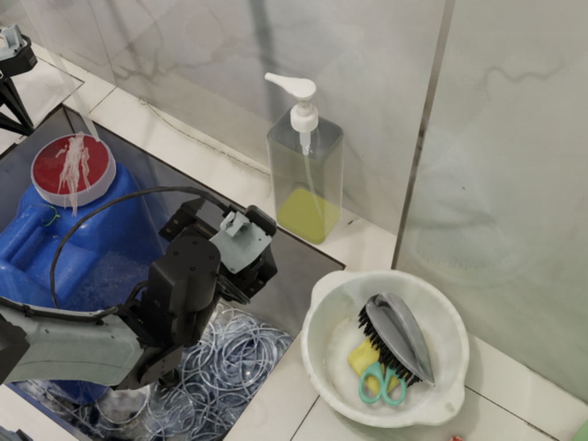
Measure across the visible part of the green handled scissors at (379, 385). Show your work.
True span ≈ 5.9 cm
Opposite edges: (368, 366), (393, 406)
Span in the image = √((393 − 368)² + (406 − 366)²) = 47 px
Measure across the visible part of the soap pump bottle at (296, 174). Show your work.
True span ≈ 9.9 cm
Opposite edges: (270, 174), (342, 176)
Span in the image = √((342 − 270)² + (176 − 174)²) = 72 px
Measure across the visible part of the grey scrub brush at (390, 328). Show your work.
True span ≈ 12.8 cm
Opposite edges: (370, 297), (424, 381)
Span in the image = √((424 − 370)² + (381 − 297)²) = 100 px
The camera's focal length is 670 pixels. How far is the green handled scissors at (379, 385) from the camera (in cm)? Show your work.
Distance from the camera = focal length × true span / span in the image = 670 × 5.9 / 47 = 84.1 cm
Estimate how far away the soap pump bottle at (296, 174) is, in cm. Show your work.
Distance from the camera = focal length × true span / span in the image = 670 × 9.9 / 72 = 92.1 cm
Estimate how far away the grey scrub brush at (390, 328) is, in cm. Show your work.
Distance from the camera = focal length × true span / span in the image = 670 × 12.8 / 100 = 85.8 cm
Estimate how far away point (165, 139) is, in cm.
112.6
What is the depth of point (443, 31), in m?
0.580
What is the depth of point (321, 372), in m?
0.871
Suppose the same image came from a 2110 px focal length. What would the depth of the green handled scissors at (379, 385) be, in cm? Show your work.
Distance from the camera = focal length × true span / span in the image = 2110 × 5.9 / 47 = 264.9 cm
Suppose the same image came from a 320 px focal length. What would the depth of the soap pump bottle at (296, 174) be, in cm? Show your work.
Distance from the camera = focal length × true span / span in the image = 320 × 9.9 / 72 = 44.0 cm
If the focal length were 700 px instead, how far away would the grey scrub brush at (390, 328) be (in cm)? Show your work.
Distance from the camera = focal length × true span / span in the image = 700 × 12.8 / 100 = 89.6 cm
